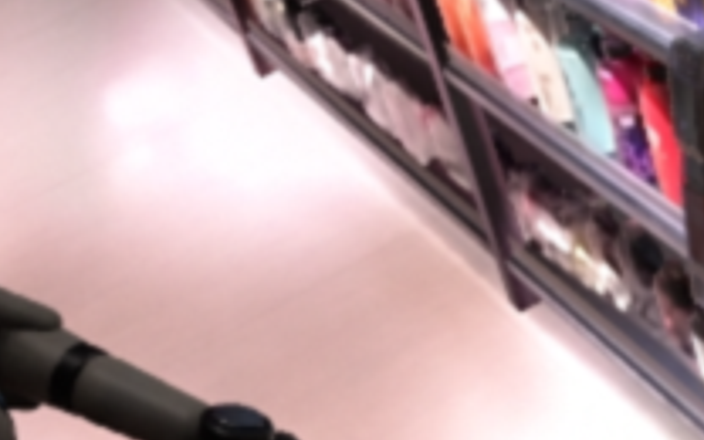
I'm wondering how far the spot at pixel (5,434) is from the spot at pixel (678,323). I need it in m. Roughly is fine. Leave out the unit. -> 1.3
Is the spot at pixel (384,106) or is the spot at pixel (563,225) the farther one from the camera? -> spot at pixel (384,106)
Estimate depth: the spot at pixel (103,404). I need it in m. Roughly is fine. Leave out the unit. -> 1.5
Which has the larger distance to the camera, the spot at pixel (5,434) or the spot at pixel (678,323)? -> spot at pixel (678,323)
